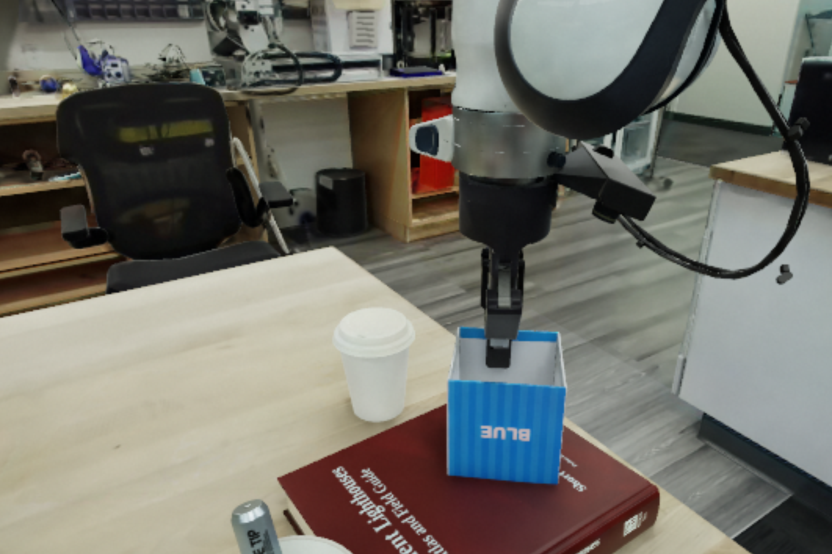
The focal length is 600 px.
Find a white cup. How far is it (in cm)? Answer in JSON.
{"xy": [373, 388], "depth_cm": 60.2}
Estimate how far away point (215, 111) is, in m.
1.863
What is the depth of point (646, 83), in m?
0.293
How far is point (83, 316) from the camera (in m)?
0.838
